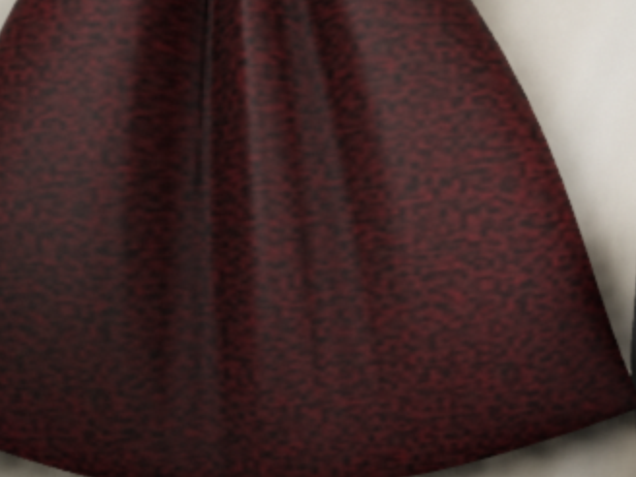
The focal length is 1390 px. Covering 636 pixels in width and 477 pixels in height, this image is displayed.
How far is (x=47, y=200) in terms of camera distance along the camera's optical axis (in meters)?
0.104

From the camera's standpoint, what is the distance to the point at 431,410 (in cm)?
10.5

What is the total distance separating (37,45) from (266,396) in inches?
1.22

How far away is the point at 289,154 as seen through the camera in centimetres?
10.5

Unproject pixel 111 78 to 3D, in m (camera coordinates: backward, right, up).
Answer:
(-0.103, -0.015, 0.012)

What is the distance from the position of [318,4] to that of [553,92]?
0.071 ft

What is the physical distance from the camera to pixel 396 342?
10.4 cm

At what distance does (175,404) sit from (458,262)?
0.96 inches

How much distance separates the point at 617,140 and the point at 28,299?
0.048 meters

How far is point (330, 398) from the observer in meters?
0.106

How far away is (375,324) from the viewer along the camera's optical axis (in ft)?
0.345

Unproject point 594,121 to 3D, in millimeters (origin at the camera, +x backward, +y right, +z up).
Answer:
(-113, 23, 10)

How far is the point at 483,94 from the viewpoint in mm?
103

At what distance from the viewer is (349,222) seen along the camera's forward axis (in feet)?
0.346
